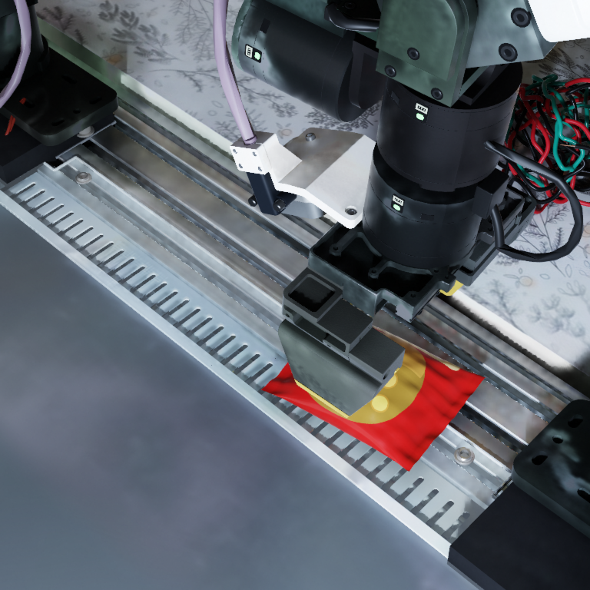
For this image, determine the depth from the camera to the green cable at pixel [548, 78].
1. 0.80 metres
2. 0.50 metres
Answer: 1
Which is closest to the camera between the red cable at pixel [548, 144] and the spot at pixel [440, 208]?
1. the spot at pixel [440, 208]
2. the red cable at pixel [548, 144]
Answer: 1
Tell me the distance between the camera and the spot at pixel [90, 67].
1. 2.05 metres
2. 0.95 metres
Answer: 2
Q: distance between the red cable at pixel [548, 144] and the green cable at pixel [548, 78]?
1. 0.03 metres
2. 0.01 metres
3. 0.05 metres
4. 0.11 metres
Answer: 3
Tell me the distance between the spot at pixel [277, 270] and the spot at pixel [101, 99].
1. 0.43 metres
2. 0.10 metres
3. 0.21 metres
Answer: 3
